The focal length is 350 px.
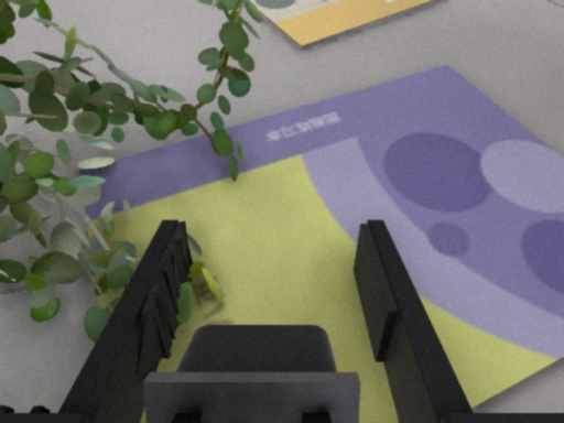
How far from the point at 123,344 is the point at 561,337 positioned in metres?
0.164

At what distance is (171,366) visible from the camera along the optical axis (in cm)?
13.5

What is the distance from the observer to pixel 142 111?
0.162m

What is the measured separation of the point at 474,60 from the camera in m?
0.264

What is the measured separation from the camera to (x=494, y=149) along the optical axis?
20.3cm

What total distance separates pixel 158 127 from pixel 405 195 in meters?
0.129

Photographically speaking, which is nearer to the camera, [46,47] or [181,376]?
[181,376]

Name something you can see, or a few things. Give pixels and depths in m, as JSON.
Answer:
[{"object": "green potted plant", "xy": [43, 107], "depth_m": 0.120}]

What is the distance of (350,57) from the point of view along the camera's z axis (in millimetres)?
266

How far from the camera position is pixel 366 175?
0.627 feet

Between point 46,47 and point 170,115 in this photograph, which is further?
point 46,47

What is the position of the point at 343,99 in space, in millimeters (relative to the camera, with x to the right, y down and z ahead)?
(40, -74, 229)

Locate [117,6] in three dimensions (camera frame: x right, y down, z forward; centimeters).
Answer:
(-14.8, -18.5, 31.3)

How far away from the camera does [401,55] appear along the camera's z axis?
0.267 meters

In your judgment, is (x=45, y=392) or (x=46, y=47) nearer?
(x=45, y=392)

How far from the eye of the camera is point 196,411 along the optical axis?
44 millimetres

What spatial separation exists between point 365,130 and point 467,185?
65mm

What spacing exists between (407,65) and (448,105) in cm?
5.5
